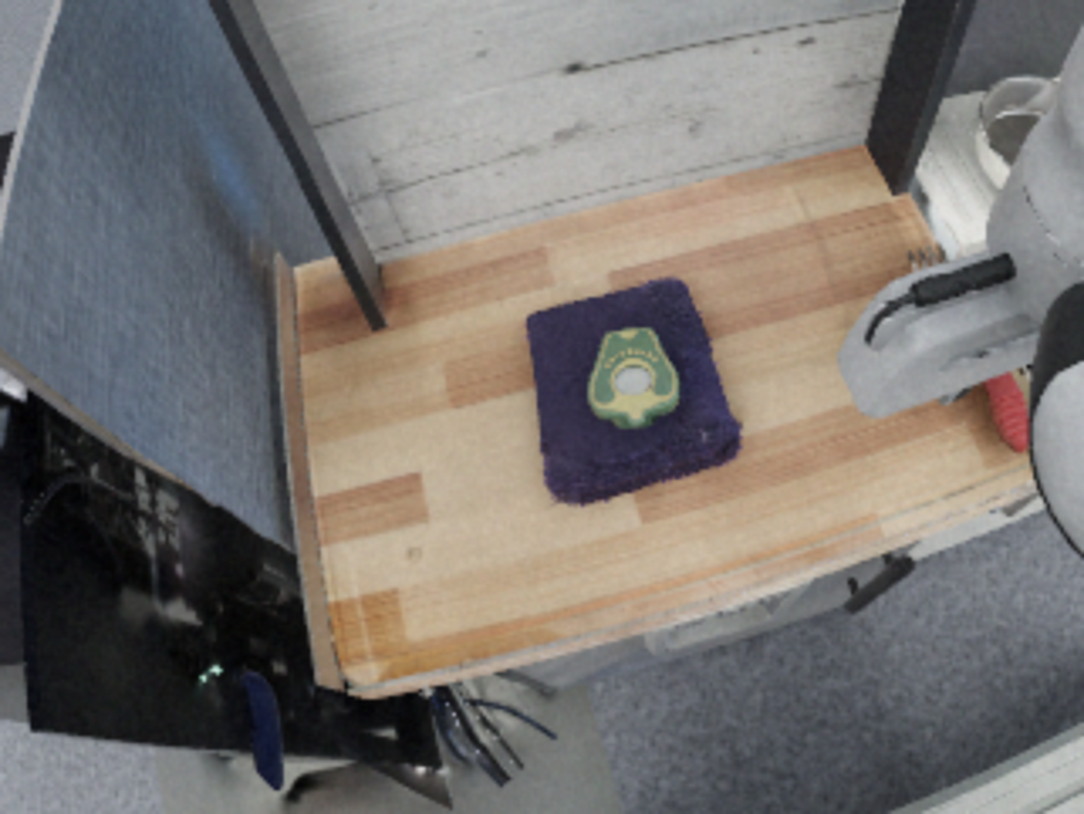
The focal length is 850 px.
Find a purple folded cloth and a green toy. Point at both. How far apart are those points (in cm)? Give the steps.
Purple folded cloth: pixel (609, 461), depth ≈ 42.0 cm
Green toy: pixel (629, 363), depth ≈ 42.7 cm
Difference in the image plane ≈ 5.0 cm
Depth difference = 42.7 - 42.0 = 0.7 cm
Straight-line distance = √(difference in the image plane² + depth difference²) = √(5.0² + 0.7²) = 5.0 cm
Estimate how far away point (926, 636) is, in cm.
84.0
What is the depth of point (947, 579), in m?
0.872
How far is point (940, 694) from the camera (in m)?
0.807
